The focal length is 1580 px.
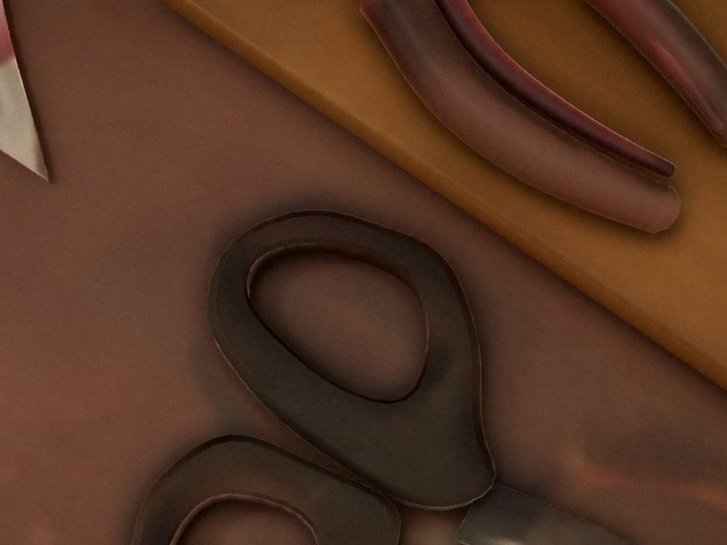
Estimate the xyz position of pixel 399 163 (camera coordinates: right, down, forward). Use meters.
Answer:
(0.008, -0.023, 0.335)

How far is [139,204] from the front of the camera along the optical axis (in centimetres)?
33.4

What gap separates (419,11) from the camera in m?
0.32

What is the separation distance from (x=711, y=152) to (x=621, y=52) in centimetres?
2.9

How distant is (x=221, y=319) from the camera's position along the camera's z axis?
0.32 m

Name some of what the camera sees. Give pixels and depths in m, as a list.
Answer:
- red pliers [429, 45]: 0.318 m
- black scissors [421, 453]: 0.309 m

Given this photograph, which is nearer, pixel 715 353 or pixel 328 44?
pixel 715 353

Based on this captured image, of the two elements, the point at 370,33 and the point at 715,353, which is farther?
the point at 370,33

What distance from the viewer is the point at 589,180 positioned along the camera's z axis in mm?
310

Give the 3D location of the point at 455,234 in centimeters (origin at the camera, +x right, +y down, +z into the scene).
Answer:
(1.9, -0.8, 33.2)

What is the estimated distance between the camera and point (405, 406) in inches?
12.28

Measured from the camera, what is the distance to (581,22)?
336mm

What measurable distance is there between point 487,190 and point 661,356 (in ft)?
0.16

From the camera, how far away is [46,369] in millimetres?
323

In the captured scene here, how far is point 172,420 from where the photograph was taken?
0.32 meters

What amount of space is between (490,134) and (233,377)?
0.236 feet

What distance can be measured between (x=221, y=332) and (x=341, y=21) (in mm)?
72
